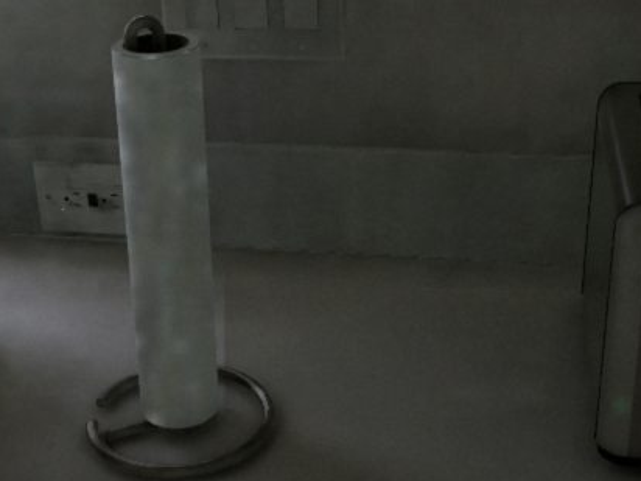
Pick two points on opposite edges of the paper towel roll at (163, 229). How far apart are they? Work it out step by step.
Actual size ≈ 5.8 cm
Opposite edges: (126, 232), (209, 226)
Apparent size = sqrt((209 - 126)^2 + (232 - 226)^2) = 83 px
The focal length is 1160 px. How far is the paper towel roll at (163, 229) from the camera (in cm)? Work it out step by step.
Distance = focal length * actual size / apparent size = 1160 * 5.8 / 83 = 81.1 cm
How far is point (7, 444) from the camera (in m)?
0.864
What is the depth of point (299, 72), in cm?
106.3
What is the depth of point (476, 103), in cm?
103.3
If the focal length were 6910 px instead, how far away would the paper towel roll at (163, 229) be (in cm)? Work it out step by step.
Distance = focal length * actual size / apparent size = 6910 * 5.8 / 83 = 482.9 cm
